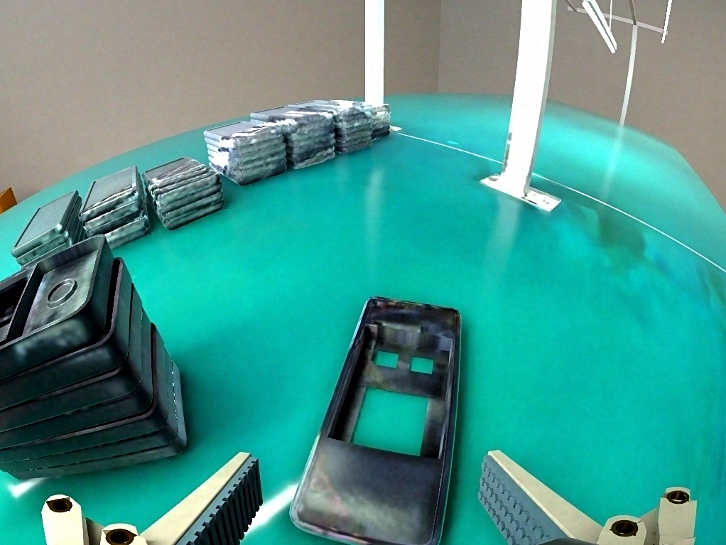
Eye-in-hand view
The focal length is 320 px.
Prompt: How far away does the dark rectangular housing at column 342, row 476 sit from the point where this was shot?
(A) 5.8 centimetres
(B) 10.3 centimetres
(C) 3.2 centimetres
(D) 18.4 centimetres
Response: (B)

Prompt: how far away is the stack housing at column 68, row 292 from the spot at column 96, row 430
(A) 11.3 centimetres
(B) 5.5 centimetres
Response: (B)

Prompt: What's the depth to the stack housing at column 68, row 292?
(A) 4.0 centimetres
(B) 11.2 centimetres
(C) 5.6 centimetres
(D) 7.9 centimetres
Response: (D)

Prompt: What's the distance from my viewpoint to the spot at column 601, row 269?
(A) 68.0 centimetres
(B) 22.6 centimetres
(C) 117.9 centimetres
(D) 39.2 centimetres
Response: (B)

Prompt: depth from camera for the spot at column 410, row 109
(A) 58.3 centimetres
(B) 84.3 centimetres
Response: (B)

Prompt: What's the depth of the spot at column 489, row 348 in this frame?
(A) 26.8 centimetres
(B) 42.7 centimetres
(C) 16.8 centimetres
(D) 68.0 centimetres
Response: (C)

